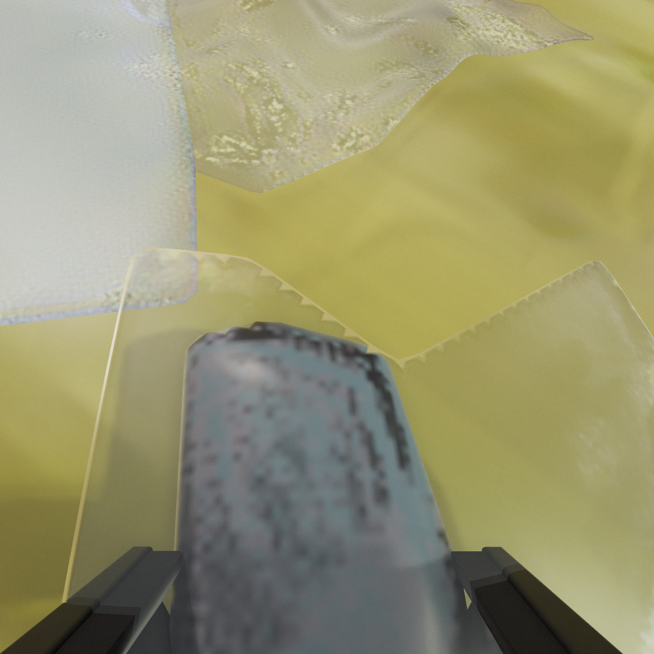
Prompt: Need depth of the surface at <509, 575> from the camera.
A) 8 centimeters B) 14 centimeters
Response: A

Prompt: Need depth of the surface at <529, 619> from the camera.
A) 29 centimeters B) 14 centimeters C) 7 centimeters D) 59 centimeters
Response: C

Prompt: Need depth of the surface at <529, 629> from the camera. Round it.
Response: 6 centimeters

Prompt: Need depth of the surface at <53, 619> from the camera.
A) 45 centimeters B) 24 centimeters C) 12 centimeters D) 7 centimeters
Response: D

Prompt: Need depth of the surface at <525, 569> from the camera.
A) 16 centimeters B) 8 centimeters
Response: B

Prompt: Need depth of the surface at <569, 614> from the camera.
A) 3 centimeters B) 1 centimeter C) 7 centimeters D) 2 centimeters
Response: C

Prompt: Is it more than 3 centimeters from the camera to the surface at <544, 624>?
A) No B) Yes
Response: B

